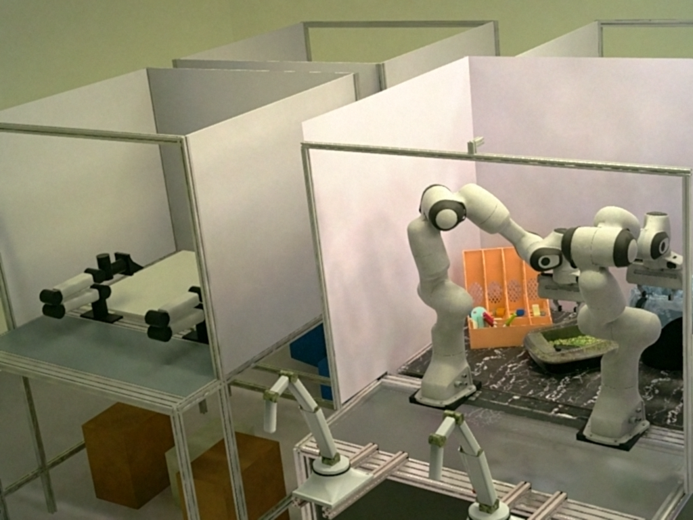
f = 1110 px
> What's the z-distance of the dark green litter box at column 553, row 367 from the camera?
~3.86 meters
> How far is the spot at pixel column 671, row 338 from me, looking through this camera?
~3.78 meters
> How much distance separates the camera from the spot at pixel column 382, row 142?
~3.87 meters
> Need depth of the spot at pixel column 675, row 204 from the camera.
~4.03 meters
> is the camera less than 1.7 meters away from the spot at pixel column 638, row 300
no
